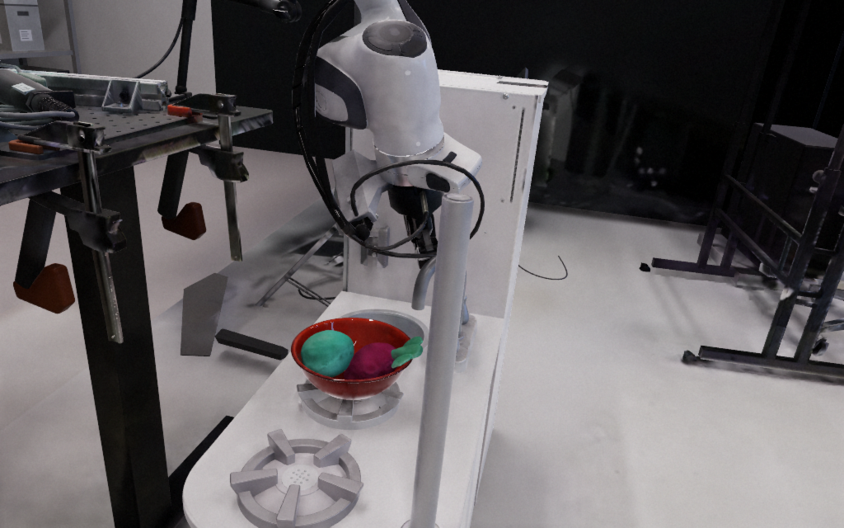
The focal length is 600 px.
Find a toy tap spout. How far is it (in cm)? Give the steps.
Position in the image: (417, 299)
Endpoints: (415, 310), (430, 259)
Span in the image = sqrt((430 - 415)^2 + (310 - 259)^2) = 53 px
Real span ≈ 7.6 cm
Distance from the camera = focal length * real span / span in the image = 600 * 7.6 / 53 = 86.0 cm
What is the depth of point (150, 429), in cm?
95.9
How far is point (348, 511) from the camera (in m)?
0.625
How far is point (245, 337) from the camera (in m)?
1.621
